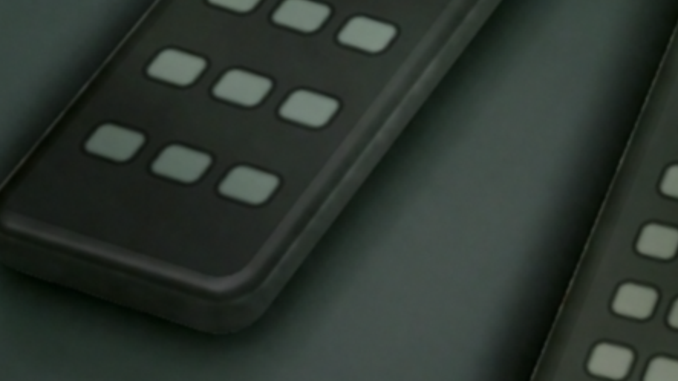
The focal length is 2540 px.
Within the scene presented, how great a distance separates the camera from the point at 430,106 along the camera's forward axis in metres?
0.413

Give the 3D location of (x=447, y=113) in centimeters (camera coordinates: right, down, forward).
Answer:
(1.8, -1.2, 41.3)

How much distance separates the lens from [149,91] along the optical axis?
389mm

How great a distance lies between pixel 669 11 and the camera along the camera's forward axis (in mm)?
421

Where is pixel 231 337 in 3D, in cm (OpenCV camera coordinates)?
(-1.7, 2.3, 39.8)

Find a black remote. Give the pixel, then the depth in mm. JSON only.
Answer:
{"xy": [271, 46], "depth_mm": 393}

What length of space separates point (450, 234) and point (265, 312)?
32mm

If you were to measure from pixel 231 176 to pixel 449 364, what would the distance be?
0.152ft

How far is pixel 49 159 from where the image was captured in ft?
1.262

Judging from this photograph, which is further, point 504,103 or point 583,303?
point 504,103

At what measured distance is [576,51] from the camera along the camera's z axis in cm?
41.8

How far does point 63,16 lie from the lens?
417 millimetres

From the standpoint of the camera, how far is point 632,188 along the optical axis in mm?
384

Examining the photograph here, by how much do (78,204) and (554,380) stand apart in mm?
76

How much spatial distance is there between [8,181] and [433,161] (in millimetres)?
70

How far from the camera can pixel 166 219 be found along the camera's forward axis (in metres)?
0.382
